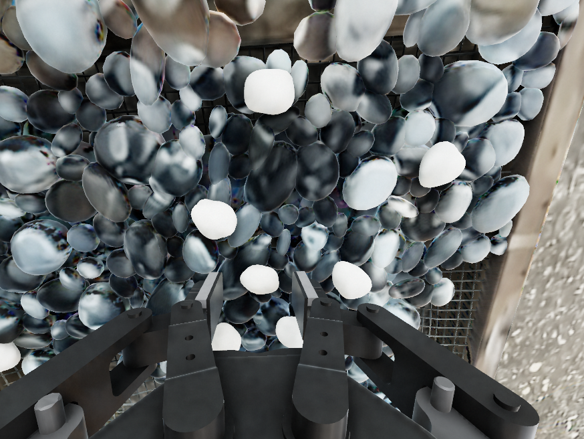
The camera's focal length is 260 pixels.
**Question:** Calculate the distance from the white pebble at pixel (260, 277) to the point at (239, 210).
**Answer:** 4.1cm

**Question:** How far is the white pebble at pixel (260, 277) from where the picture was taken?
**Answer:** 14.4cm

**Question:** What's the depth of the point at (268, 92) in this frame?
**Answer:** 12.0cm

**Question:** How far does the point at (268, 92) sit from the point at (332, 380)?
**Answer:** 11.5cm

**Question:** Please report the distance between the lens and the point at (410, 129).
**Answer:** 14.6cm

